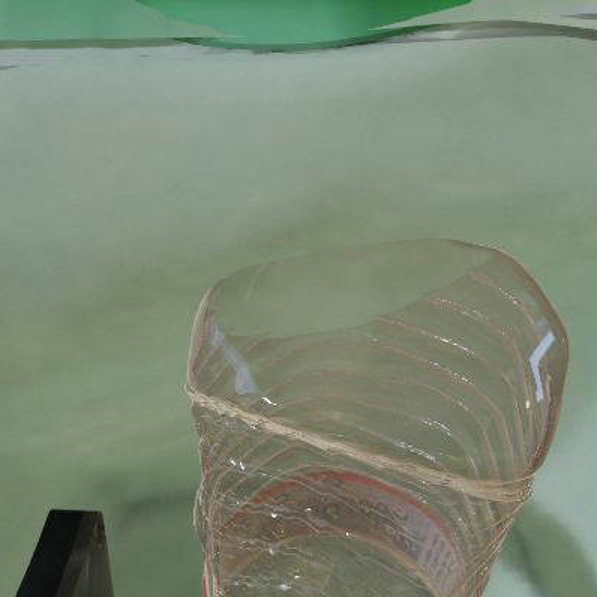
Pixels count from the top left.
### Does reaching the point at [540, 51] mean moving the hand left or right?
Right.

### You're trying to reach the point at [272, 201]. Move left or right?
Left.

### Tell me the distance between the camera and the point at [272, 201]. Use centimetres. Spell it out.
Sixteen centimetres.

